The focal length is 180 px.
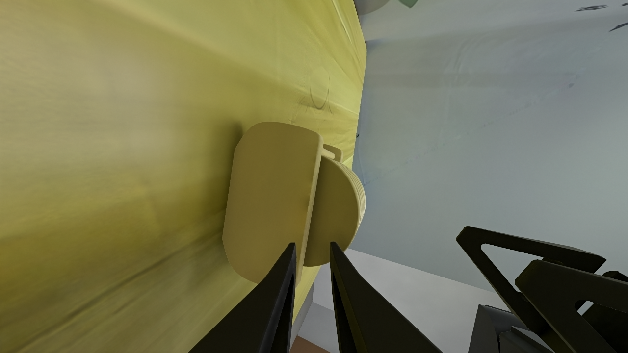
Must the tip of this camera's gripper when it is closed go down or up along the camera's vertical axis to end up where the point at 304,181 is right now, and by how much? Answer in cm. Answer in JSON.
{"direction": "up", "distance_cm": 3.9}

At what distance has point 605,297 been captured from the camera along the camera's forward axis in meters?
0.07

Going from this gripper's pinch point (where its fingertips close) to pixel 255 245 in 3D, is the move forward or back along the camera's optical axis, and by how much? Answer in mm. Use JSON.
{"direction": "forward", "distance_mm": 22}

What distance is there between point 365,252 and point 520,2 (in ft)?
2.59

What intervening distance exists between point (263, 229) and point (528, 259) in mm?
864

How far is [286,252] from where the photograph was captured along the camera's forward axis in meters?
0.09

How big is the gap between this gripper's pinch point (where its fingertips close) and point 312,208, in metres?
0.03

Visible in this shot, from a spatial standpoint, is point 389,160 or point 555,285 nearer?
point 555,285

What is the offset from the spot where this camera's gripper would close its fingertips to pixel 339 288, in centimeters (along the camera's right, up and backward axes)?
(1.1, -0.2, 3.1)

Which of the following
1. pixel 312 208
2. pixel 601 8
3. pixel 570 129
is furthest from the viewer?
pixel 570 129

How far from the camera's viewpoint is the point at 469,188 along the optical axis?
0.59 metres

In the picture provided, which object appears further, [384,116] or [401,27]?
[384,116]

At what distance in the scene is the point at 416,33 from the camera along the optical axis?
464 mm

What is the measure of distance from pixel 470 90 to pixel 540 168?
0.29 meters

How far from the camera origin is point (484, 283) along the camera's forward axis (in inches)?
24.90

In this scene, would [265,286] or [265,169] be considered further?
[265,169]

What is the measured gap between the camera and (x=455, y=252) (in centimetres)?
64.4

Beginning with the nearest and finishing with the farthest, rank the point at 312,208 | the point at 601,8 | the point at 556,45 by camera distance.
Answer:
the point at 312,208
the point at 601,8
the point at 556,45

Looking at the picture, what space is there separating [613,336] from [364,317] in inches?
7.75

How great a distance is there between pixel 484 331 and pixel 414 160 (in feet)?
1.50

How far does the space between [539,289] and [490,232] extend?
7.1 cm

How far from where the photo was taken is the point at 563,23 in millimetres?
386

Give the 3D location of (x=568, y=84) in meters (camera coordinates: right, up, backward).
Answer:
(0.644, 0.233, -0.462)

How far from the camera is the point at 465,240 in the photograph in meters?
0.14

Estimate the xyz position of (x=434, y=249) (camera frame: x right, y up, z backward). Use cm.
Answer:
(44.1, -26.6, -66.6)

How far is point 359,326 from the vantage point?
1.82 inches

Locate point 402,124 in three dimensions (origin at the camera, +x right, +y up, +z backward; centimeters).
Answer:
(30.2, 17.7, -62.4)
